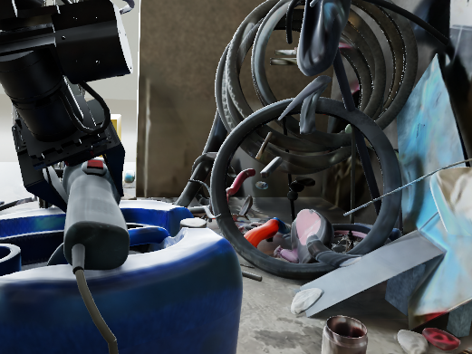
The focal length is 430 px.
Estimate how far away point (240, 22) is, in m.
2.169
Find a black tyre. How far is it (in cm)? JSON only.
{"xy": [231, 147], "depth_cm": 162.0}
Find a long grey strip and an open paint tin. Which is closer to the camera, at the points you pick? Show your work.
Long grey strip: pixel (340, 285), depth ~ 126.6 cm
Open paint tin: pixel (342, 340), depth ~ 94.0 cm
Depths: 94.0 < 126.6
Answer: open paint tin
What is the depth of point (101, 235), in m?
0.383
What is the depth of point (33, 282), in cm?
36.8
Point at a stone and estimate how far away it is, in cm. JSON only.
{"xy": [411, 342], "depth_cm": 106.9}
